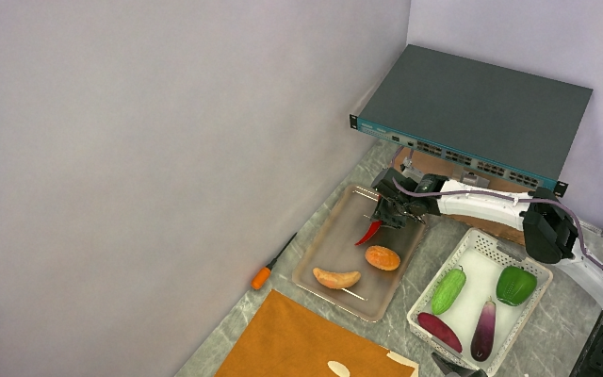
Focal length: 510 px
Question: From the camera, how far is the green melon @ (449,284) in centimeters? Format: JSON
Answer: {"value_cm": 121}

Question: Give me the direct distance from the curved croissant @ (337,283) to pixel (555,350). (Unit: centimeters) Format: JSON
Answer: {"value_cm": 51}

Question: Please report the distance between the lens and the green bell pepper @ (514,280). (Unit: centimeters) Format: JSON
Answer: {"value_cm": 118}

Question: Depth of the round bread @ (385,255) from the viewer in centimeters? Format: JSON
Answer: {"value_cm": 127}

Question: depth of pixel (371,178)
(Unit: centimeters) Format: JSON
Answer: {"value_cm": 145}

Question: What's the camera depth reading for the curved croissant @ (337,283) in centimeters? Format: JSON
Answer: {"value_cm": 125}

